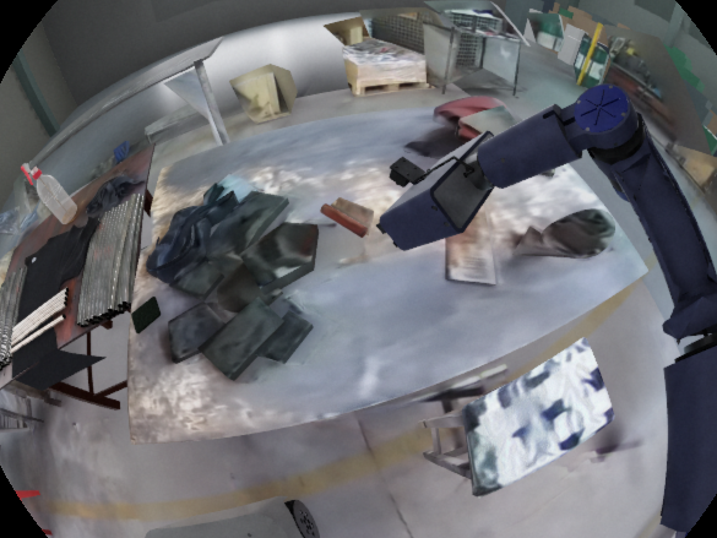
(1) Check if pixel 663,251 is closer to camera than the block seen at 341,215. Yes or no?
Solution: Yes.
(2) Check if the stool seen at 498,458 is closer to camera than pixel 617,128. Yes or no?
Solution: No.
(3) Check if the steel rod seen at 128,250 is closer to camera than pixel 684,218. Yes or no?
Solution: No.
(4) Check if pixel 625,143 is closer to camera than the dark blue rag seen at 180,239. Yes or no?
Solution: Yes.
